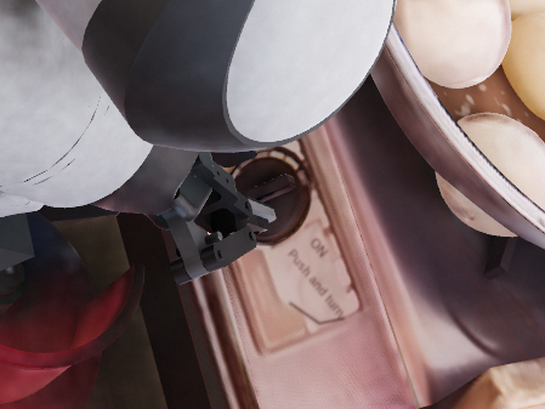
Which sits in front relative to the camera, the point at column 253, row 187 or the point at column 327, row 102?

the point at column 327, row 102

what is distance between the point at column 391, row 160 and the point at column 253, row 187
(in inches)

3.4 in

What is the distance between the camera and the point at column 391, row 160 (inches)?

26.4 in

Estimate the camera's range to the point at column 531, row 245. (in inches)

27.7 in

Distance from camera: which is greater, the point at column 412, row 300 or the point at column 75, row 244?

the point at column 75, row 244

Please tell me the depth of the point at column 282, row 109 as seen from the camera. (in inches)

12.3 in

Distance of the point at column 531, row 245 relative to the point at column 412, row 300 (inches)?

4.5 in

